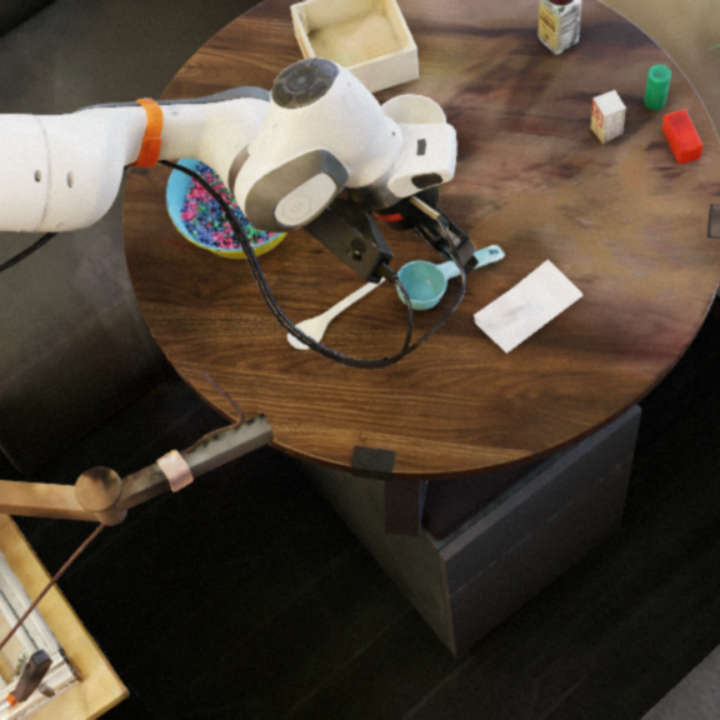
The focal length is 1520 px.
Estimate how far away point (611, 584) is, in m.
2.74
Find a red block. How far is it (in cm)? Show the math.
Location: (681, 136)
Opposite edges: (671, 113), (693, 160)
Size in pixels = √((693 − 671)² + (160 − 113)²) = 52 px
True size ≈ 6.6 cm
Distance = focal length × true size ÷ size in pixels = 1520 × 6.6 ÷ 52 = 192.9 cm
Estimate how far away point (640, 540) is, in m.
2.78
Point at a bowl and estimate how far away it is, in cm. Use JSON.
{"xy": [173, 193], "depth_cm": 187.1}
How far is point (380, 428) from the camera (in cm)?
177.6
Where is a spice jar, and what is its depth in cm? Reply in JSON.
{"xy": [553, 28], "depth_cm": 196.1}
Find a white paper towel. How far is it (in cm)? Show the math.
Location: (555, 290)
Opposite edges: (488, 335), (566, 276)
Size in pixels = √((566 − 488)² + (335 − 276)²) = 98 px
True size ≈ 12.3 cm
Distance = focal length × true size ÷ size in pixels = 1520 × 12.3 ÷ 98 = 190.8 cm
